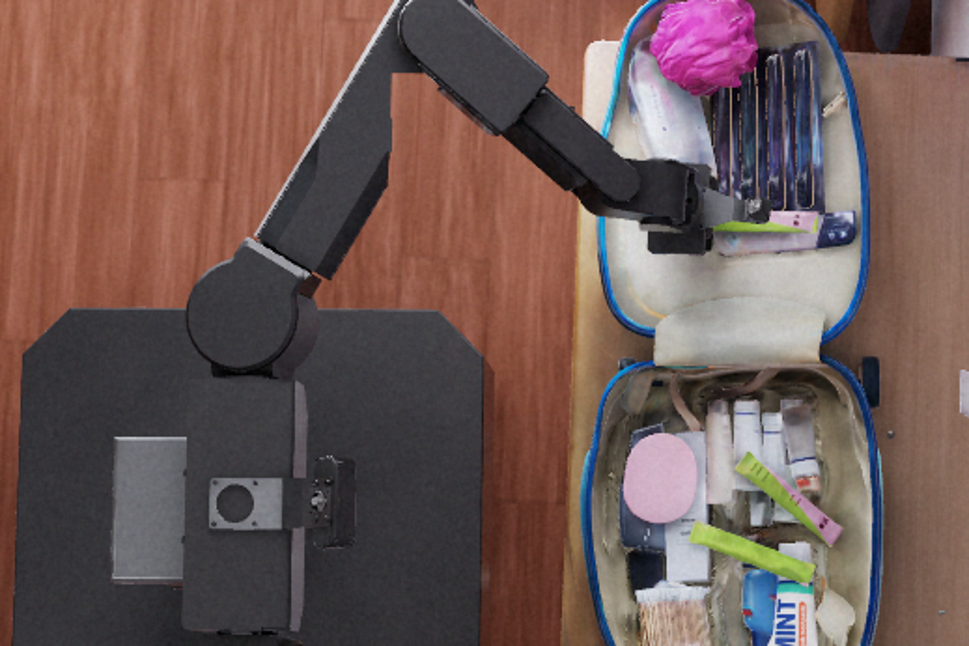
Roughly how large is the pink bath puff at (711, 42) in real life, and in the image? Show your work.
True size ≈ 11.7 cm
Opposite edges: (655, 58), (754, 30)
Size in pixels = √((754 - 655)² + (58 - 30)²) = 103 px
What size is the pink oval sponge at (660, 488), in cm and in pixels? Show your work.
True size ≈ 9.9 cm
Opposite edges: (660, 433), (660, 522)
Size in pixels = 522 - 433 = 89 px
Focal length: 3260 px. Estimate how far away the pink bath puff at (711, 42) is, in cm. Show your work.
Distance = focal length · true size / size in pixels = 3260 · 11.7 / 103 = 370.3 cm
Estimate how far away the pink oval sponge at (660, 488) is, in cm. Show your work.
Distance = focal length · true size / size in pixels = 3260 · 9.9 / 89 = 362.6 cm
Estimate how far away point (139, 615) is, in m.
4.201
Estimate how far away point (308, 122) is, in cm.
455.1
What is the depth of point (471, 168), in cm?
453.1
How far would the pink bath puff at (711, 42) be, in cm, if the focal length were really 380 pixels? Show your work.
Distance = focal length · true size / size in pixels = 380 · 11.7 / 103 = 43.2 cm
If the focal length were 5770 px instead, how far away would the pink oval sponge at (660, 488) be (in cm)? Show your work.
Distance = focal length · true size / size in pixels = 5770 · 9.9 / 89 = 641.8 cm
